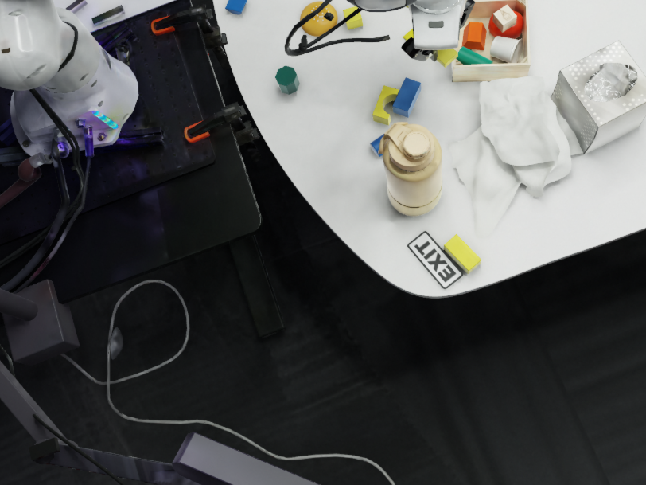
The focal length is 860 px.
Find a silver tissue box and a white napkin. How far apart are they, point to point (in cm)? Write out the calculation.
Silver tissue box: pixel (613, 110), depth ≈ 136.1 cm
White napkin: pixel (538, 154), depth ≈ 142.8 cm
Difference across the image ≈ 11.9 cm
Depth difference = 142.8 − 136.1 = 6.7 cm
Total distance = √(difference across the image² + depth difference²) = √(11.9² + 6.7²) = 13.7 cm
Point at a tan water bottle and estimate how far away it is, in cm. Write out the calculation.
Position in the image: (423, 197)
Edge pixels: (386, 179), (441, 171)
Size in pixels = √((441 − 386)² + (179 − 171)²) = 56 px
Physical size ≈ 8.7 cm
Depth = focal length × physical size ÷ size in pixels = 860 × 8.7 ÷ 56 = 133.6 cm
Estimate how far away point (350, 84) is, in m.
1.594
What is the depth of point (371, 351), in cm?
212.2
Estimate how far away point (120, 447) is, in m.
2.155
